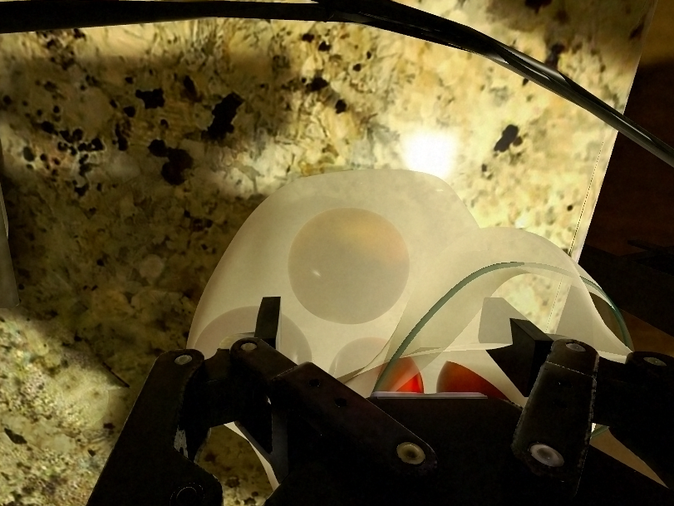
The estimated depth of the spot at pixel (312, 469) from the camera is 0.07 metres.
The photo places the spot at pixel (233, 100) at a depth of 0.21 metres.
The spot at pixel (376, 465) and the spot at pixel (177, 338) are 0.22 metres apart.
